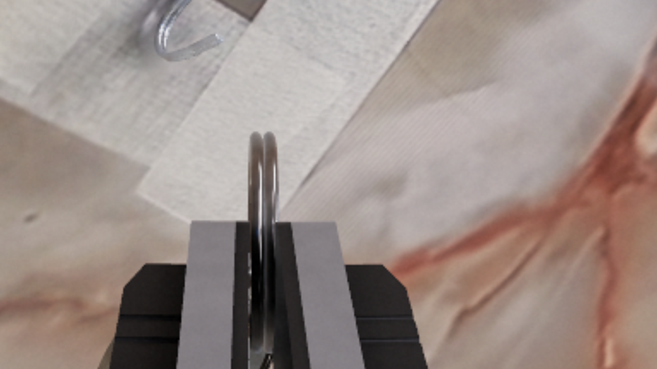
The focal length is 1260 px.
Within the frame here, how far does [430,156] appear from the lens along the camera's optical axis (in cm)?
27.5

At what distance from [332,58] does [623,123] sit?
8.6 cm

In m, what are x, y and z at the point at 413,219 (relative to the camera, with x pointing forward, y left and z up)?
(0.286, -0.019, -0.008)

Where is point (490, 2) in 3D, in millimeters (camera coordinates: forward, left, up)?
(252, -32, 36)

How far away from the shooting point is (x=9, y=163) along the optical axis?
0.226m

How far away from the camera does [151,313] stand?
130 mm

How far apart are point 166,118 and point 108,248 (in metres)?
0.033

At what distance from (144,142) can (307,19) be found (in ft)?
0.126

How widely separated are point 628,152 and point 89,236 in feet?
0.436

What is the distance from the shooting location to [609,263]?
332 millimetres

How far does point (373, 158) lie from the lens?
0.267 metres

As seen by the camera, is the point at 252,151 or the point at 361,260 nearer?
the point at 252,151

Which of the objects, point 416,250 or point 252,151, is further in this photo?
point 416,250

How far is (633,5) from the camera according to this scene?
0.892ft

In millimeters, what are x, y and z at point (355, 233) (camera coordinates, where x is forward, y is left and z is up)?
(281, -6, -11)

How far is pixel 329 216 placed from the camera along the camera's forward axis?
0.897ft

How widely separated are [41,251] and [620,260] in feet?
0.524

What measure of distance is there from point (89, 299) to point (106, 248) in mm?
14

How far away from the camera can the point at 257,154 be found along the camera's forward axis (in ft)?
0.485

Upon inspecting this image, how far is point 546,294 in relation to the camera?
1.081ft
